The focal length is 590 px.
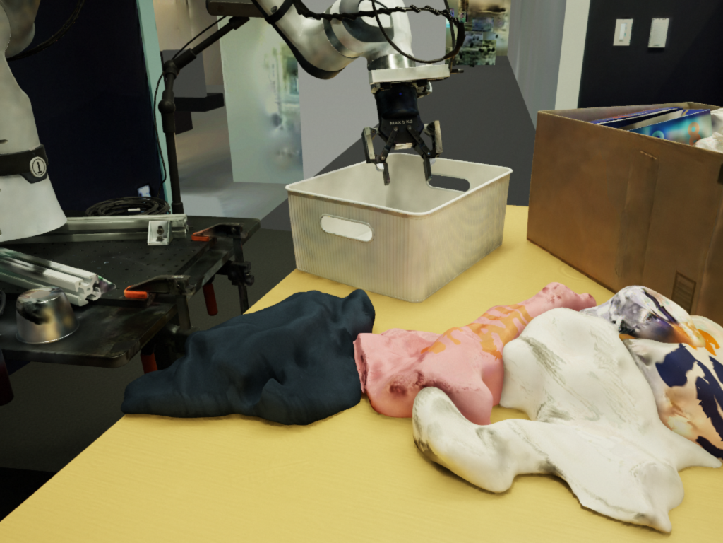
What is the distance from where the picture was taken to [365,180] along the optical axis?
4.147 feet

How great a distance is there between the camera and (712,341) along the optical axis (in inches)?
26.37

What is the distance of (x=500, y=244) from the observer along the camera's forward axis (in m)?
1.23

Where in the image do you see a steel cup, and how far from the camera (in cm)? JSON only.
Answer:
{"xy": [37, 319], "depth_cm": 78.8}

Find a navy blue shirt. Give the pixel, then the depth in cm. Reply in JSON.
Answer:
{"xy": [313, 332], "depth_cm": 75.8}

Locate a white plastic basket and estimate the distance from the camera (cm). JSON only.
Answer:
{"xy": [438, 230], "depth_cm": 96.8}

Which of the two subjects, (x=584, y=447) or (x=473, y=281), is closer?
(x=584, y=447)

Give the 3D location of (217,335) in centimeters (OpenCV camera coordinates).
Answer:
(-17.5, 7.7, 71.7)

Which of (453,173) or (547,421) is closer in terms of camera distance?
(547,421)

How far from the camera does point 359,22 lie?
0.98 metres

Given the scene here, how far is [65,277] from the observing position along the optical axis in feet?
2.88

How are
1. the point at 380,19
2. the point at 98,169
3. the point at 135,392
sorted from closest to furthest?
1. the point at 135,392
2. the point at 380,19
3. the point at 98,169

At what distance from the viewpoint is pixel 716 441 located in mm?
605

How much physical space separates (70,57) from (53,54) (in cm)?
9.0

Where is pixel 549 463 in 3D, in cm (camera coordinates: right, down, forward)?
(18.7, 19.1, 58.8)

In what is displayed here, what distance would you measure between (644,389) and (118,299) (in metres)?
0.72

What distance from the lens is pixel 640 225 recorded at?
919mm

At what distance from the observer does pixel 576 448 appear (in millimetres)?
592

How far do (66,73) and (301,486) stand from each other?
2.25 meters

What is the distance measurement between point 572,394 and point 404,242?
15.16 inches

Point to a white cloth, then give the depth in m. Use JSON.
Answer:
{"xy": [583, 423], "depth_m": 0.625}
